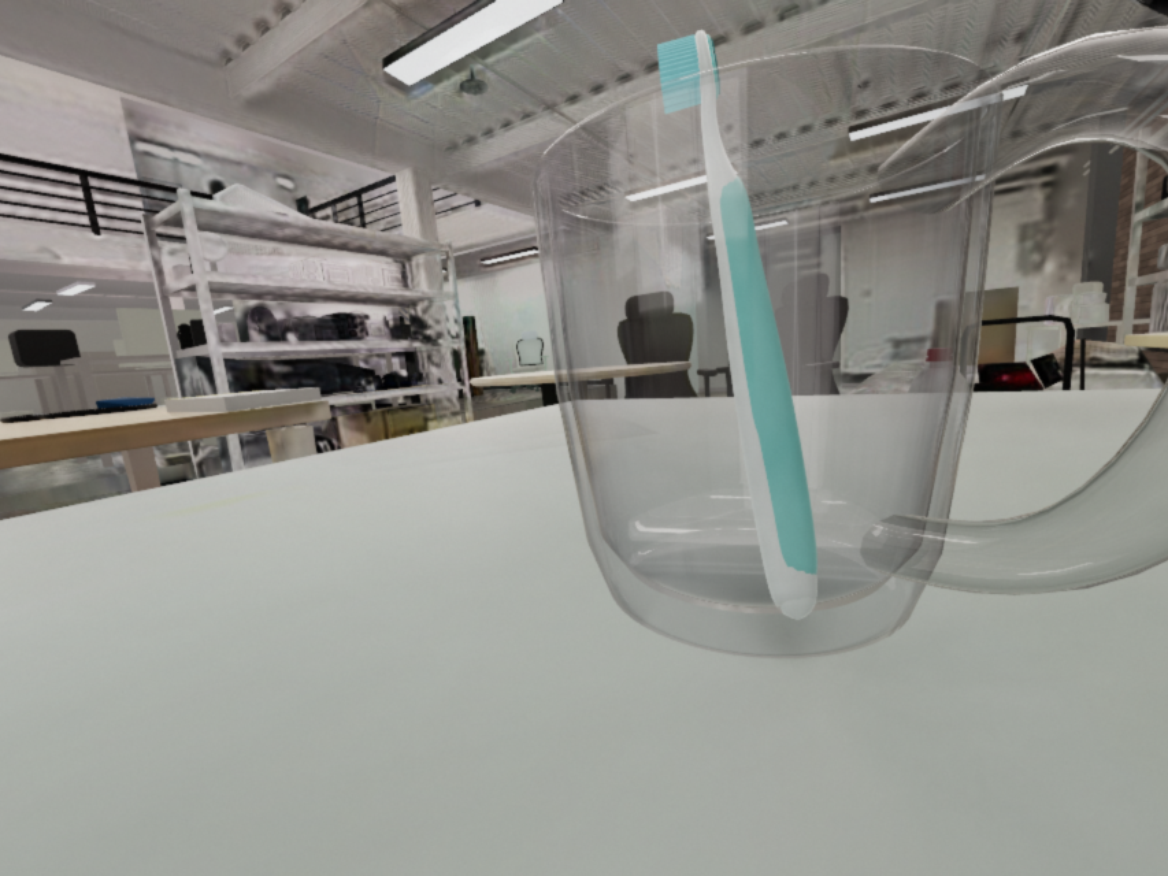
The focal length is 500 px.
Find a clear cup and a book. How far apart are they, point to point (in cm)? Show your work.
Clear cup: pixel (733, 331), depth ≈ 6.5 cm
Book: pixel (251, 400), depth ≈ 96.3 cm
Offset in the image plane ≈ 68.9 cm
Depth offset = 96.3 − 6.5 = 89.8 cm
Distance = √(offset in the image plane² + depth offset²) = √(68.9² + 89.8²) = 113.2 cm
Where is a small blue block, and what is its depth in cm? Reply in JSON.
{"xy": [114, 409], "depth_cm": 123.3}
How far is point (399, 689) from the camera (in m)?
0.08
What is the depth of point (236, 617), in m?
0.11
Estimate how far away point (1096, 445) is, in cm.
20.5
